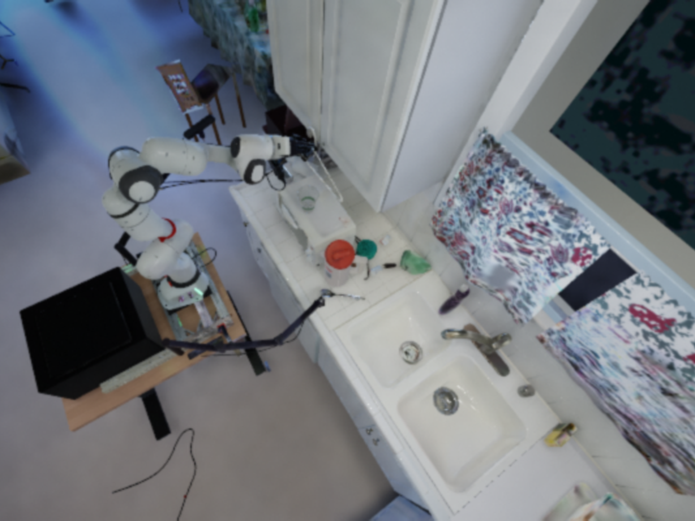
closest between the cabinet door near (368,34) and pixel (69,386) = the cabinet door near (368,34)
the computer near (86,319) observed depth = 1.26 metres
farthest of the purple soap bottle near (457,301) and pixel (373,146) = the purple soap bottle near (457,301)
pixel (283,220) z-depth = 1.78 metres
pixel (232,489) range from camera = 1.99 metres
pixel (187,472) depth from viewpoint = 2.00 metres
